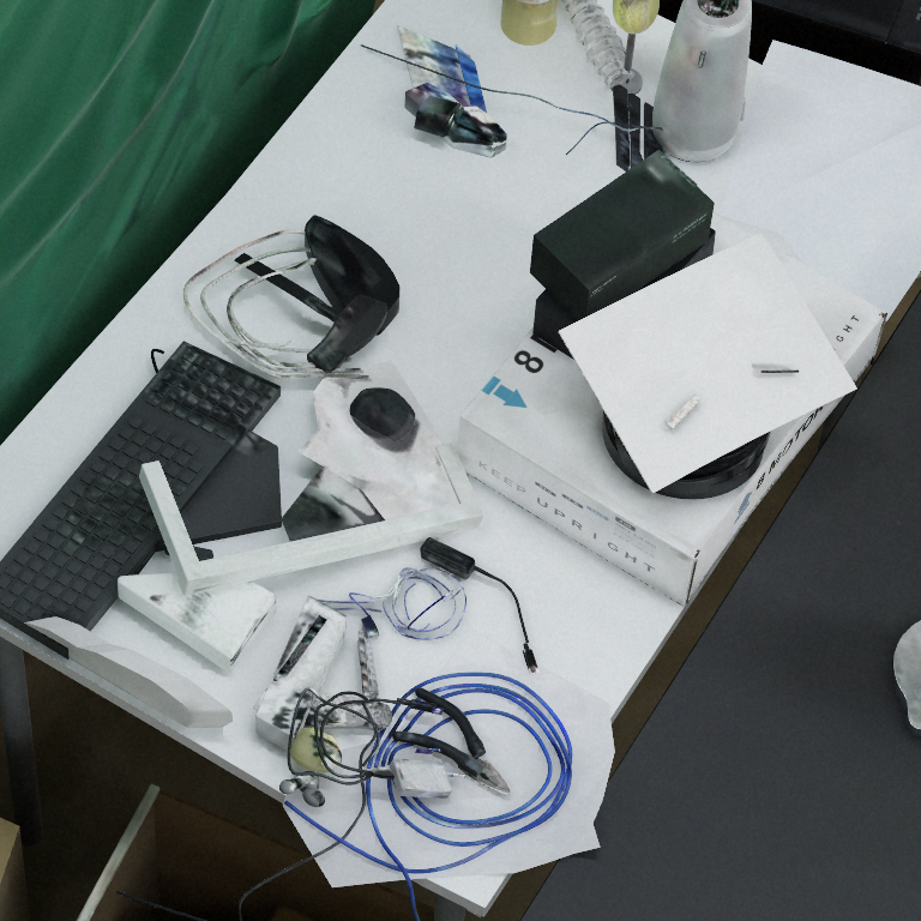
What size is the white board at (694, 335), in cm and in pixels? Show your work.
Physical span ≈ 21.5 cm
Edges: (665, 278), (749, 441)
Span in the image = √((749 - 665)² + (441 - 278)²) = 183 px
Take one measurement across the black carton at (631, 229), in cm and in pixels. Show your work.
Physical span ≈ 21.3 cm
Edges: (546, 288), (697, 185)
Span in the image = √((697 - 546)² + (288 - 185)²) = 183 px
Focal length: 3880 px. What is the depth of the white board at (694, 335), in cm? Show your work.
Depth = focal length · physical span / span in the image = 3880 · 21.5 / 183 = 455.8 cm
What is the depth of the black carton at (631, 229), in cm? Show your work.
Depth = focal length · physical span / span in the image = 3880 · 21.3 / 183 = 451.6 cm
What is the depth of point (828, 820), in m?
4.37
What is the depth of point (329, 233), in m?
4.77
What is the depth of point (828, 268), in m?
4.79
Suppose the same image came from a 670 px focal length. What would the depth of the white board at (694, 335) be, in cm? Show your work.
Depth = focal length · physical span / span in the image = 670 · 21.5 / 183 = 78.7 cm
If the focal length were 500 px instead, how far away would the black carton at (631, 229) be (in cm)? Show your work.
Depth = focal length · physical span / span in the image = 500 · 21.3 / 183 = 58.2 cm
